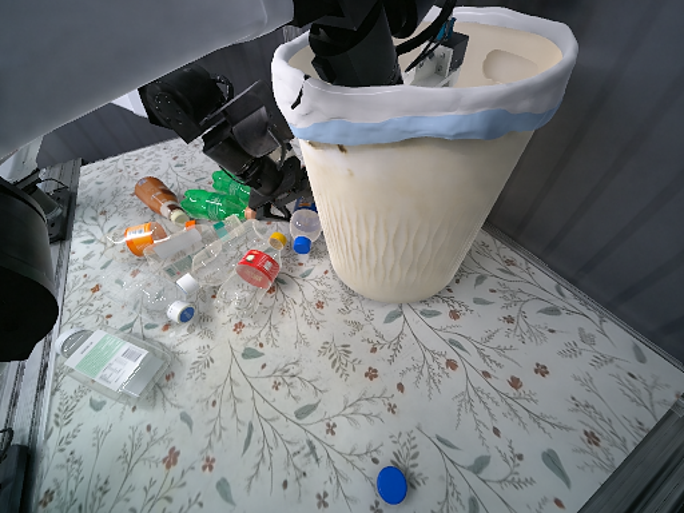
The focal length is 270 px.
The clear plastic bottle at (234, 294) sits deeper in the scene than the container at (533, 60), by 110 millimetres.
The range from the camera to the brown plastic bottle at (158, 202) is 550 millimetres.
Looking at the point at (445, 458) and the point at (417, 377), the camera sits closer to the point at (445, 458).
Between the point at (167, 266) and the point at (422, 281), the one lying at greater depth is the point at (167, 266).
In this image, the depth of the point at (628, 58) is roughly 288 millimetres.
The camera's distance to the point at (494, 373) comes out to 342 millimetres.
